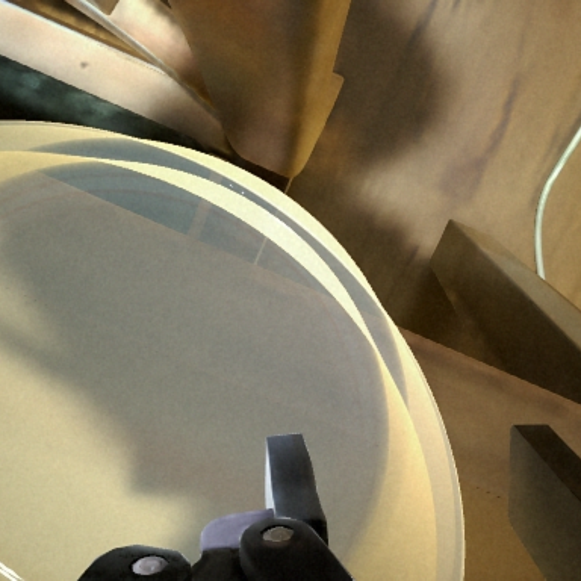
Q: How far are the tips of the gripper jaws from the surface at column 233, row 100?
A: Looks like 12.0 centimetres.
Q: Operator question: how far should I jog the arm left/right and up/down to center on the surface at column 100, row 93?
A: 11.0 centimetres left and 7.2 centimetres up, roughly.
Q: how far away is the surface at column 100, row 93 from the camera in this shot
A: Close to 51.9 centimetres.
